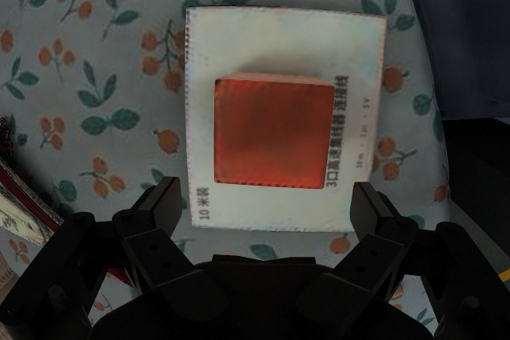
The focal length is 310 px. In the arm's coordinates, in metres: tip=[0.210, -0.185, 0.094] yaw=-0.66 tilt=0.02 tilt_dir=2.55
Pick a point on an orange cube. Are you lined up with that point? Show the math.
Orange cube: at (264, 148)
Spot straight below the gripper: (268, 163)
Error right in the image ≈ -0.003 m
Error up in the image ≈ 0.010 m
Image right, in the arm's axes = (cos(yaw), sin(yaw)) = (cos(-0.66), sin(-0.66)) = (0.790, -0.613)
Image up, in the arm's axes = (-sin(yaw), cos(yaw)) = (0.613, 0.790)
Move = error right * image right + error up * image up = -0.003 * (0.790, -0.613) + 0.010 * (0.613, 0.790) = (0.004, 0.010) m
Goal = tip + move = (0.210, -0.185) + (0.004, 0.010) = (0.214, -0.175) m
Length of the move = sqrt(0.004^2 + 0.010^2) = 0.011 m
Lined up (within 0.02 m)? 0.011 < 0.02, so yes
